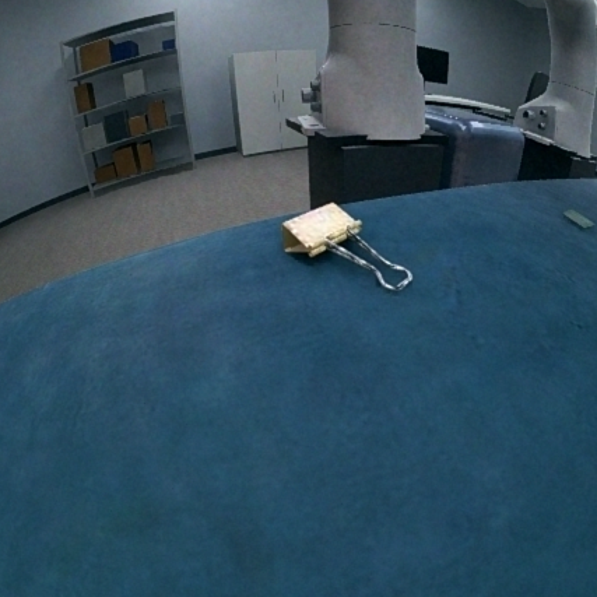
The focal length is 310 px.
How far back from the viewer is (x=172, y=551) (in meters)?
0.050

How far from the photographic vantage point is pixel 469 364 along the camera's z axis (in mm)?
85

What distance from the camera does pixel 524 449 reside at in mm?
61

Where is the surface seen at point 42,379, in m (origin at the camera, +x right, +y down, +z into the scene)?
(-0.098, 0.031, 0.088)

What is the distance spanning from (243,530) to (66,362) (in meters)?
0.090

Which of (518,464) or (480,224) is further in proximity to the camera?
(480,224)

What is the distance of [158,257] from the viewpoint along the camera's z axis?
14.7cm

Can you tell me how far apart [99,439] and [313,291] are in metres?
0.090

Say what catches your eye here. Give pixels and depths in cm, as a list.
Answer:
- pale yellow binder clip (330, 232): 13.4 cm

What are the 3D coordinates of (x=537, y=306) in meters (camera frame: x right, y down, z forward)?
(0.097, 0.004, 0.101)

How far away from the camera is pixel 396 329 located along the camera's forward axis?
10.0 cm

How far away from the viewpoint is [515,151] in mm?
421

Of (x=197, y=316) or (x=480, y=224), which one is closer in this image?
(x=197, y=316)

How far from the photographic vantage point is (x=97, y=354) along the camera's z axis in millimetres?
98

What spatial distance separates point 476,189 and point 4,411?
0.307 m

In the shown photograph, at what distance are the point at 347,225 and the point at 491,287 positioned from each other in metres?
0.069

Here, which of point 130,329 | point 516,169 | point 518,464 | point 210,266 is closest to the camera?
point 518,464

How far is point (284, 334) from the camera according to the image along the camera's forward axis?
10.2 cm
